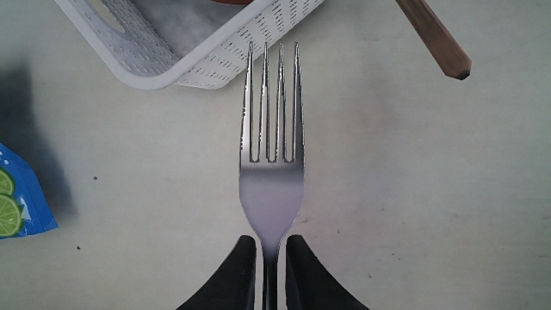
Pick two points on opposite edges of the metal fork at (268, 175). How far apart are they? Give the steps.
Real span ≈ 2.5 cm
Opposite edges: (238, 175), (304, 175)
Span in pixels = 304 - 238 = 66 px
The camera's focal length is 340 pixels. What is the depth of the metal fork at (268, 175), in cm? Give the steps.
Distance from the camera = focal length · real span / span in pixels = 340 · 2.5 / 66 = 12.9 cm
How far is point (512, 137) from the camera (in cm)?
21.4
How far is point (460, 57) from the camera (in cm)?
8.8
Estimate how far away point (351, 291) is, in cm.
22.9
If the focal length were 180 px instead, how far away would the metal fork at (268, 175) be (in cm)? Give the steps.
Distance from the camera = focal length · real span / span in pixels = 180 · 2.5 / 66 = 6.8 cm
